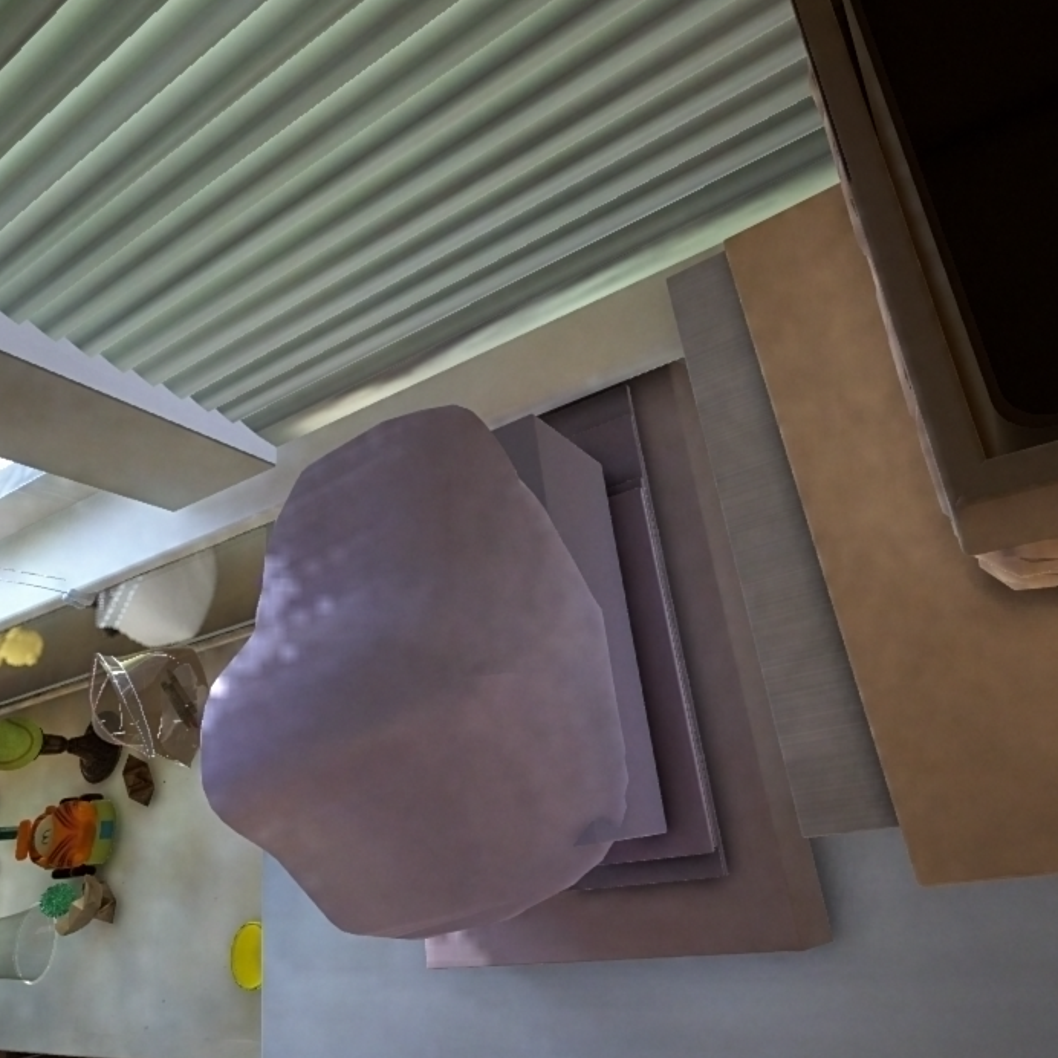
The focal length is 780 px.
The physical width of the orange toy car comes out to one hundred twenty-eight millimetres.
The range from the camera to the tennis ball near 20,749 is nine hundred thirty-eight millimetres.
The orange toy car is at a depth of nine hundred fifty-one millimetres.
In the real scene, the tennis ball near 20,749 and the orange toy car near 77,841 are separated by one hundred thirty-one millimetres, point to point.
